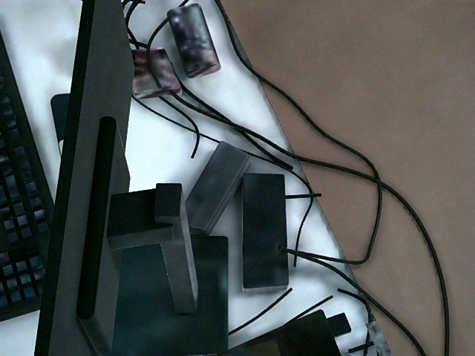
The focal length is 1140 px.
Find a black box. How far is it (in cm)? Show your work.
Position in the image: (261, 276)
Edge pixels: (264, 173), (265, 291)
Apparent span = √((265 - 264)² + (291 - 173)²) = 118 px
True span ≈ 15.7 cm
Depth = focal length · true span / apparent span = 1140 · 15.7 / 118 = 151.7 cm
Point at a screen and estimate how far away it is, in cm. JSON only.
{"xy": [138, 239], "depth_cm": 117.3}
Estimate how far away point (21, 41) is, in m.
1.601
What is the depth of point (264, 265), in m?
1.446
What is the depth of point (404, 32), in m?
1.591
